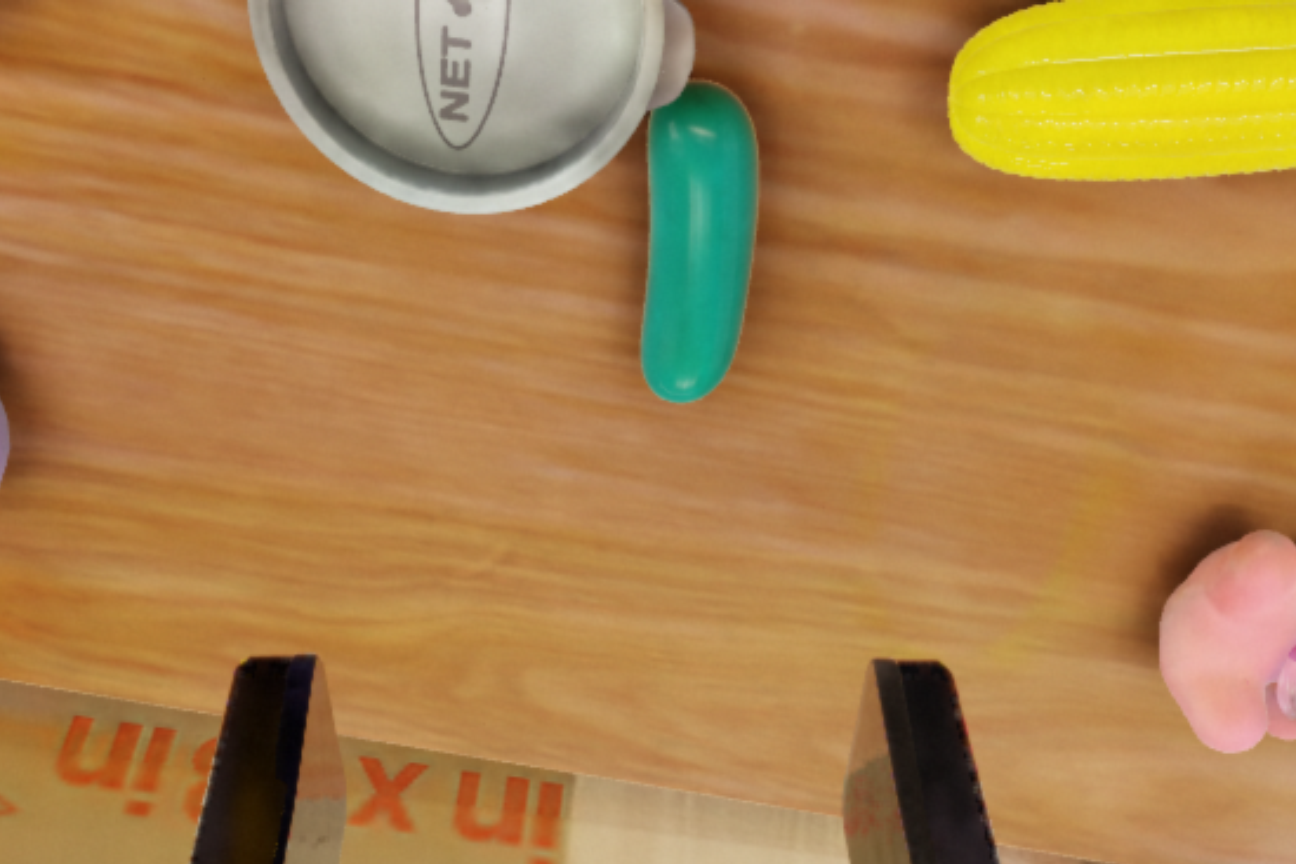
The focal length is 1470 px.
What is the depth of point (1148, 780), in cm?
42.7
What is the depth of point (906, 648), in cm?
39.7
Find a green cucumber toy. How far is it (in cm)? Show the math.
Pixel: (682, 144)
Edge pixels: (650, 239), (754, 243)
Span in pixels = sqrt((754 - 650)^2 + (243 - 239)^2) = 104 px
True span ≈ 2.1 cm
Depth = focal length * true span / span in pixels = 1470 * 2.1 / 104 = 29.7 cm
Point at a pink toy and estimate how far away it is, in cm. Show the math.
Pixel: (1245, 660)
Edge pixels: (1251, 534), (1251, 748)
Span in pixels = 748 - 534 = 214 px
True span ≈ 5.2 cm
Depth = focal length * true span / span in pixels = 1470 * 5.2 / 214 = 35.7 cm
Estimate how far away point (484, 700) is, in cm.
42.4
